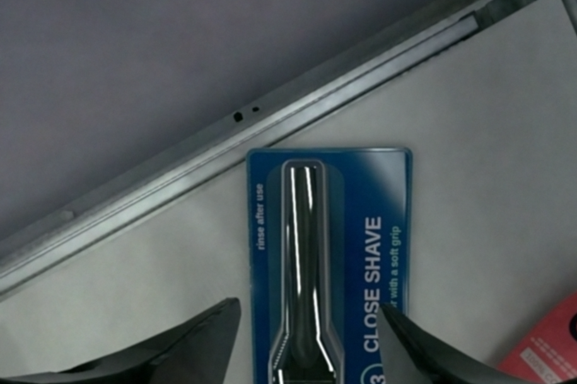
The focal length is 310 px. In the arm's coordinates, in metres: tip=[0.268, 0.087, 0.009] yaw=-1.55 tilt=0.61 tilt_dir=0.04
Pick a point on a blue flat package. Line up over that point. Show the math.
Blue flat package: at (339, 247)
Going straight down, the gripper lands at: (313, 271)
Error right in the picture ≈ 0.015 m
Error up in the picture ≈ 0.011 m
Picture right, in the arm's axes = (cos(yaw), sin(yaw)) = (cos(-1.55), sin(-1.55)) = (0.021, -1.000)
Picture up, in the arm's axes = (-sin(yaw), cos(yaw)) = (1.000, 0.021)
Move = error right * picture right + error up * picture up = 0.015 * (0.021, -1.000) + 0.011 * (1.000, 0.021) = (0.011, -0.015) m
New position = tip + move = (0.268, 0.087) + (0.011, -0.015) = (0.279, 0.072) m
Length of the move = sqrt(0.011^2 + (-0.015)^2) = 0.019 m
Lined up to begin with (within 0.02 m)? 0.019 < 0.02, so yes
